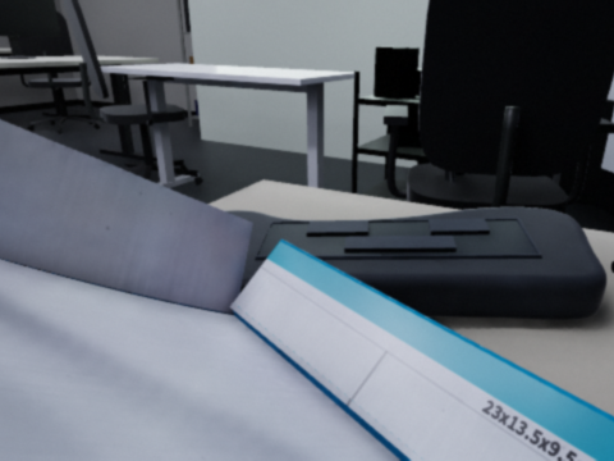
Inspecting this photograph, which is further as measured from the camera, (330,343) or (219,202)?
(219,202)

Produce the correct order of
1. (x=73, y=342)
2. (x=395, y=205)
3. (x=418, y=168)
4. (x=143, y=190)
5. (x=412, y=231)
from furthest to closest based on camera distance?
1. (x=418, y=168)
2. (x=395, y=205)
3. (x=412, y=231)
4. (x=143, y=190)
5. (x=73, y=342)

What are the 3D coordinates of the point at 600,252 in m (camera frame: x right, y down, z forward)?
(0.182, 0.014, 0.277)

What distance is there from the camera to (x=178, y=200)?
17.8 cm

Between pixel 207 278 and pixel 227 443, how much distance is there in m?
0.091

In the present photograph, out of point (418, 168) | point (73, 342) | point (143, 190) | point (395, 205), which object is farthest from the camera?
point (418, 168)

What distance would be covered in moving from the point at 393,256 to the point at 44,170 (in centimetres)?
14.3

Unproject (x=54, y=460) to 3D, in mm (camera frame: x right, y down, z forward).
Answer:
(-34, 31, 67)

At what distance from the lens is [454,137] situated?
122.6 centimetres

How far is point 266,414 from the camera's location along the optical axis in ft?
0.377

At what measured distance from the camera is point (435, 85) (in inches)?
46.00

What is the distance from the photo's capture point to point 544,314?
0.204 meters

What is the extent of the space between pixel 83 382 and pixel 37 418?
1.7 cm

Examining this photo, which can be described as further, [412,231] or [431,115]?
[431,115]

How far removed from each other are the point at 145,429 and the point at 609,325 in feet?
0.671

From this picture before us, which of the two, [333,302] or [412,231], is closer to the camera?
[333,302]

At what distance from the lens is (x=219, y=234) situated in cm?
18.8

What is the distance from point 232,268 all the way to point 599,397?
0.145 m

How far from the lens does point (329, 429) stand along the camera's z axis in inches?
4.80

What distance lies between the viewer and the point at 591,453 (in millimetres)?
103

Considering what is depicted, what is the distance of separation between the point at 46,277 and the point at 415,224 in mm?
182

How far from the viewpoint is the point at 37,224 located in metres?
0.142

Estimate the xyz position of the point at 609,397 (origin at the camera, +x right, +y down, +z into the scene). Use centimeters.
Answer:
(11.0, 6.1, 16.2)
